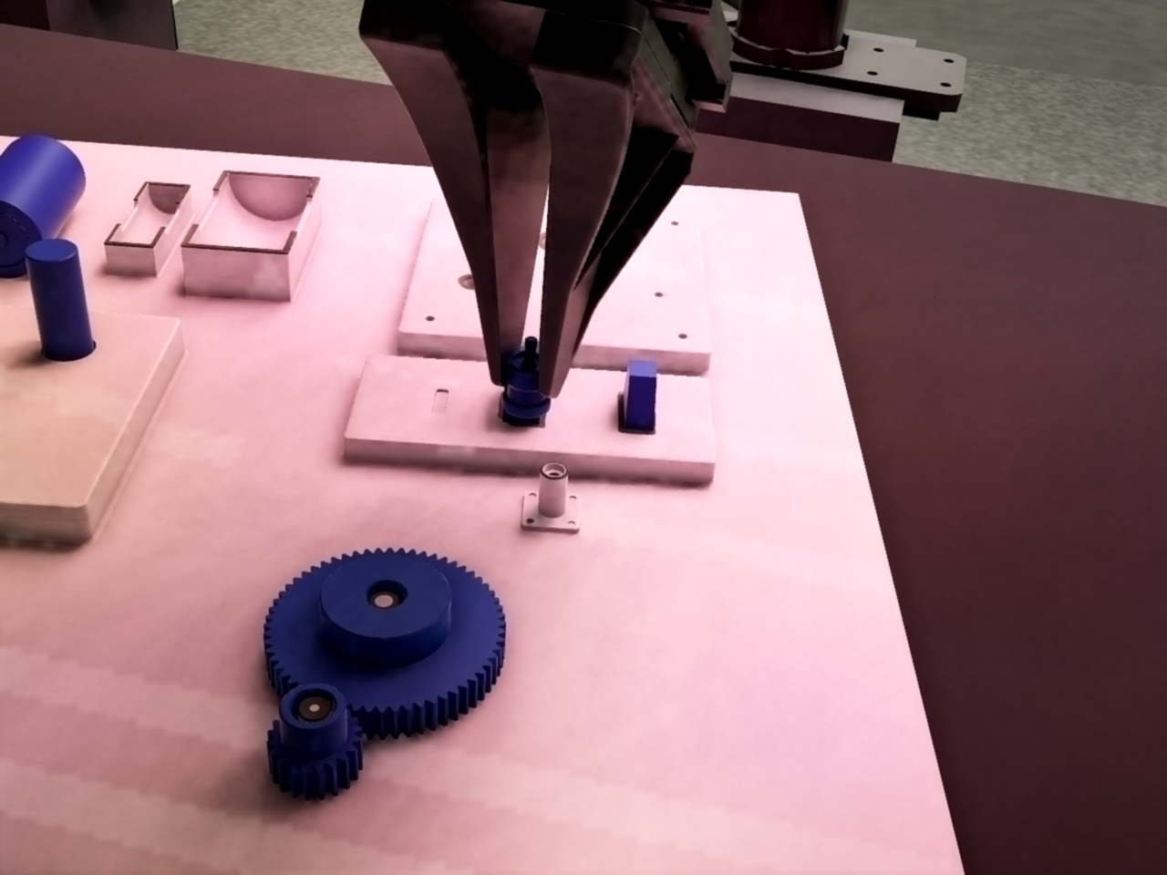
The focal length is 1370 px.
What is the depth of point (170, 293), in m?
0.51
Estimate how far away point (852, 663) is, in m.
0.37
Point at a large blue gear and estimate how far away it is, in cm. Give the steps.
Location: (453, 640)
Opposite edges: (264, 643), (504, 643)
Span in pixels = 504 − 264 = 240 px
Physical span ≈ 6.1 cm
Distance = focal length × physical span ÷ span in pixels = 1370 × 6.1 ÷ 240 = 34.8 cm
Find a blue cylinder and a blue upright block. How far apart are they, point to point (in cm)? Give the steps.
Blue cylinder: pixel (55, 322), depth ≈ 43.3 cm
Blue upright block: pixel (645, 371), depth ≈ 43.6 cm
Gap in the image plane ≈ 18.8 cm
Depth gap = 43.6 − 43.3 = 0.3 cm
Distance = √(gap in the image plane² + depth gap²) = √(18.8² + 0.3²) = 18.8 cm
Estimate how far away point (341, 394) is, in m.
0.46
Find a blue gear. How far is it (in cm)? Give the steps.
Location: (290, 755)
Opposite edges: (311, 683), (317, 797)
Span in pixels = √((317 − 311)² + (797 − 683)²) = 114 px
Physical span ≈ 2.7 cm
Distance = focal length × physical span ÷ span in pixels = 1370 × 2.7 ÷ 114 = 32.4 cm
